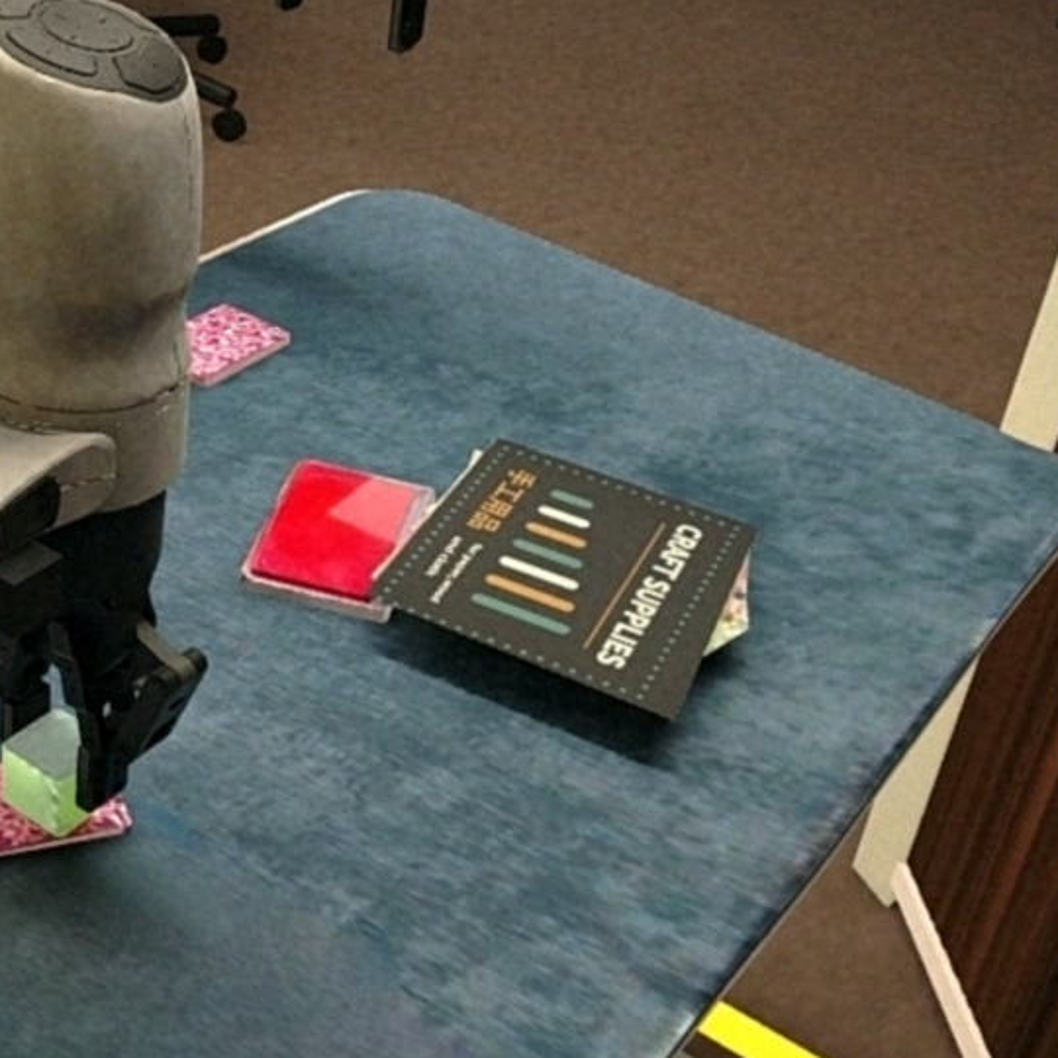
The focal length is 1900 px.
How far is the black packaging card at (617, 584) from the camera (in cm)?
107.8
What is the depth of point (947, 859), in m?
1.842
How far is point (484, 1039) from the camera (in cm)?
80.4
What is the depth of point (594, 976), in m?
0.843
